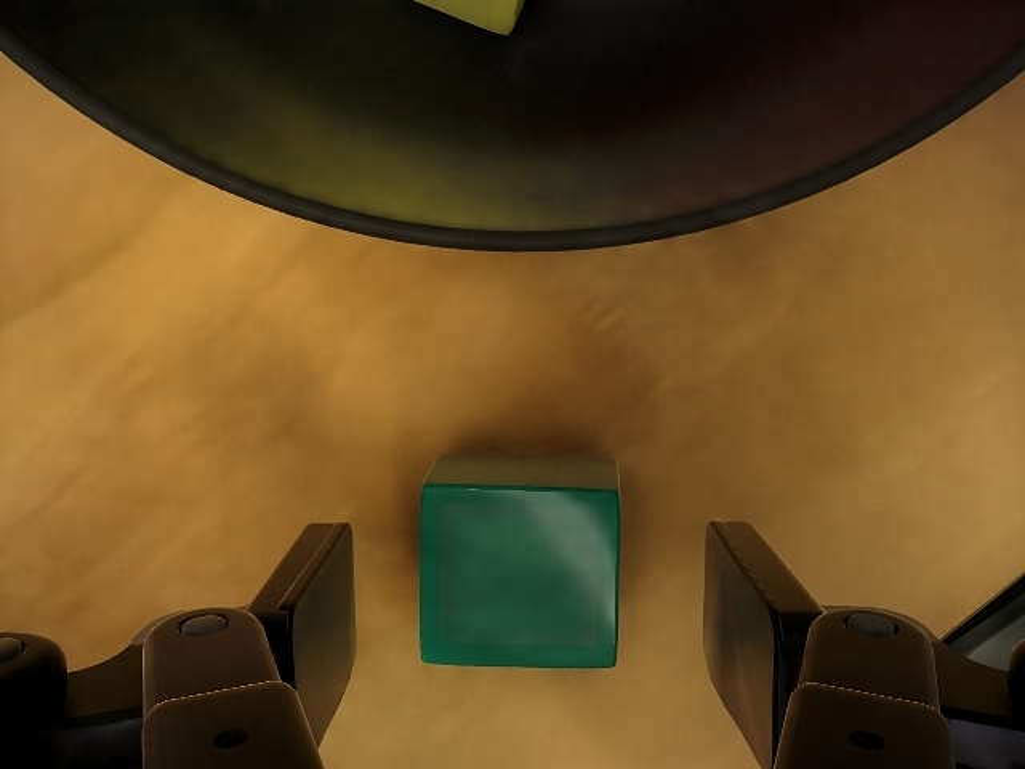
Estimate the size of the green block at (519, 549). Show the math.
Actual size ≈ 3.8 cm
Edge pixels: (519, 453), (519, 668)
Size in the image = 668 − 453 = 215 px
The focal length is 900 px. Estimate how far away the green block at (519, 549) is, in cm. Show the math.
Depth = focal length × actual size ÷ size in the image = 900 × 3.8 ÷ 215 = 15.9 cm
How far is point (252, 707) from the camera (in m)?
0.070
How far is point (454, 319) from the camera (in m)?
0.168
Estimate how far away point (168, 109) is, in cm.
11.1
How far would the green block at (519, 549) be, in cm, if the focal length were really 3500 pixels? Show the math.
Depth = focal length × actual size ÷ size in the image = 3500 × 3.8 ÷ 215 = 61.9 cm
